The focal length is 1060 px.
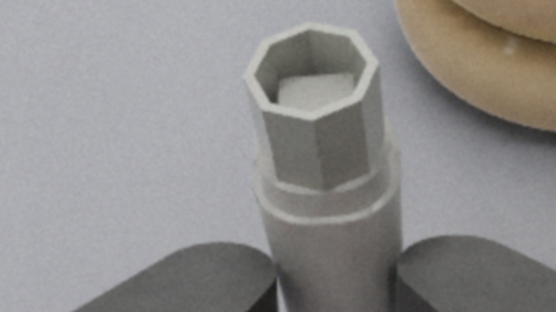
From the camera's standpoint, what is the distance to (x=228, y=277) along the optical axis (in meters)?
0.159

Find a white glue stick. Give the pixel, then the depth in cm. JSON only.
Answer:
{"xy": [323, 180], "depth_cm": 14.5}

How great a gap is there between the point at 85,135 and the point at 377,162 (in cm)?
16.6

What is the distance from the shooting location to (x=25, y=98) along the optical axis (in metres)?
0.312

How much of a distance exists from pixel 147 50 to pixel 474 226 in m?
0.115

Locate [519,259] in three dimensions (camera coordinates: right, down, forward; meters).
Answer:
(0.037, 0.016, 0.160)

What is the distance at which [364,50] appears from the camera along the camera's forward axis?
142mm

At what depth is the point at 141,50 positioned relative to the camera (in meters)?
0.321

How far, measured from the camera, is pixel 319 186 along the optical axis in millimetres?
146

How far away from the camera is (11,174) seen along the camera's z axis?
0.293m

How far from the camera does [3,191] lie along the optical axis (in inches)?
11.40

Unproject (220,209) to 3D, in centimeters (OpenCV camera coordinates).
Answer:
(-1.5, 1.4, 27.8)

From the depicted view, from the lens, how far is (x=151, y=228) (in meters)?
0.276
